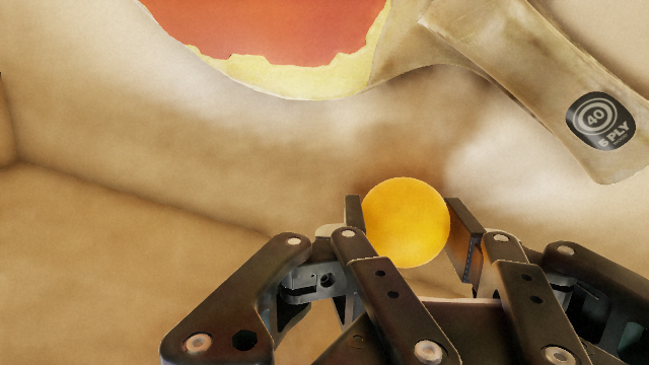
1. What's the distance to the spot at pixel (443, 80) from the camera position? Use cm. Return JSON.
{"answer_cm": 15.0}
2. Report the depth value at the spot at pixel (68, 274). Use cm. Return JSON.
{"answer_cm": 15.2}
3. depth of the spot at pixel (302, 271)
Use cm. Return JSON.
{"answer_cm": 11.7}
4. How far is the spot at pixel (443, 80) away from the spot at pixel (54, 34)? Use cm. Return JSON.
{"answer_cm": 17.2}
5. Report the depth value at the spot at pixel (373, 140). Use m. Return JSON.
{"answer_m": 0.167}
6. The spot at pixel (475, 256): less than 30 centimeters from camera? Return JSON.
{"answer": true}
